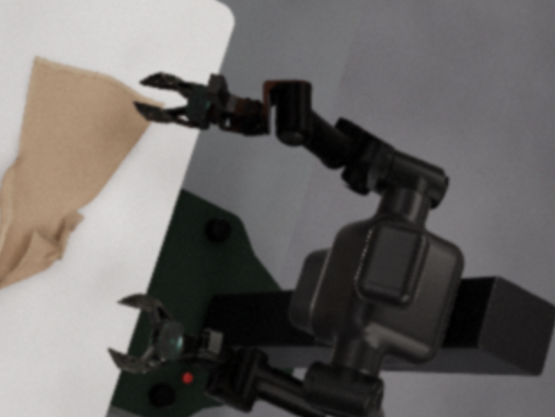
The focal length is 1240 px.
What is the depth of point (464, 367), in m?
2.557
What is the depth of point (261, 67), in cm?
382.3
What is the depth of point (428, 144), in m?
4.152
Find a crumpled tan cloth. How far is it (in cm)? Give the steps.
Position in the image: (91, 120)
Edges: (50, 267), (102, 73)
Span in the image = sqrt((102 - 50)^2 + (267 - 73)^2) = 201 px
Actual span: about 44.3 cm
Distance from the camera = focal length * actual span / span in the image = 1240 * 44.3 / 201 = 273.3 cm
